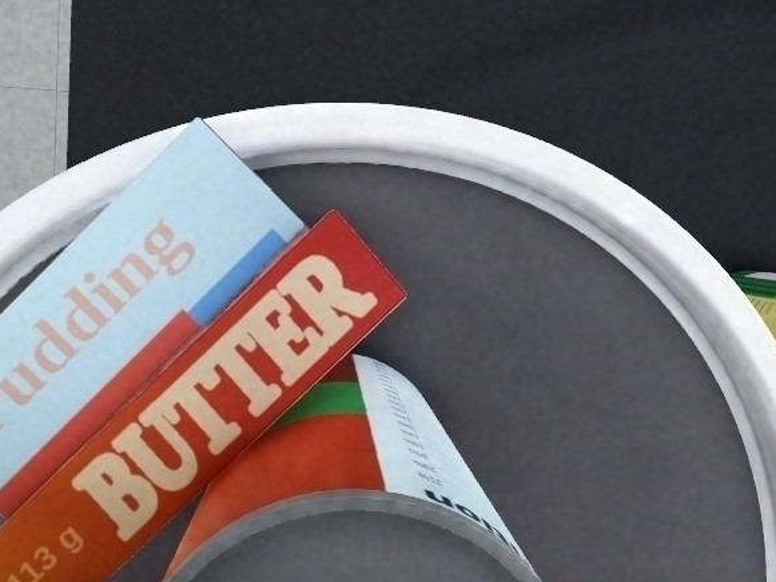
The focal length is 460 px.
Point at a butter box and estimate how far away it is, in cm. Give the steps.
Position in the image: (194, 437)
Opposite edges: (143, 389), (221, 472)
Size in pixels = √((221 - 143)² + (472 - 389)²) = 114 px
Real size ≈ 2.1 cm
Distance = focal length · real size / size in pixels = 460 · 2.1 / 114 = 8.5 cm
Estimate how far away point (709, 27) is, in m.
0.299
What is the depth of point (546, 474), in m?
0.142
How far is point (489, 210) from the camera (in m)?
0.138
